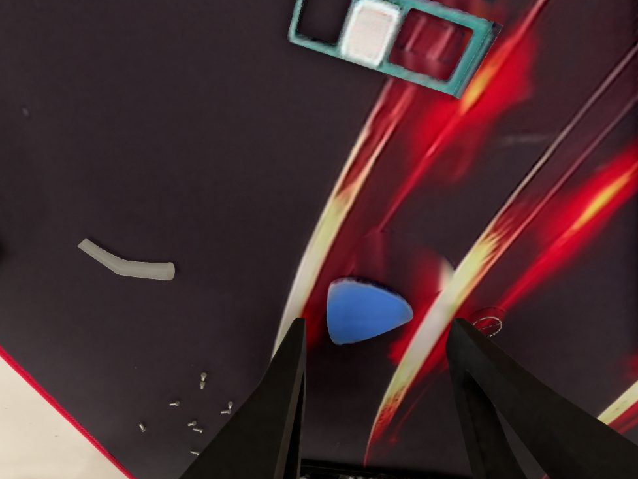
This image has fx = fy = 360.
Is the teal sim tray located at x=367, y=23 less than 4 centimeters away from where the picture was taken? No
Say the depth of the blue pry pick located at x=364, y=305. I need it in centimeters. 11.7 centimeters
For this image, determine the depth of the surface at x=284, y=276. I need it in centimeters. 11.3 centimeters
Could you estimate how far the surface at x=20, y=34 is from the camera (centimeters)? 7.6 centimeters
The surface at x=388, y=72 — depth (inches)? 3.0 inches
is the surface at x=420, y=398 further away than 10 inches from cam No
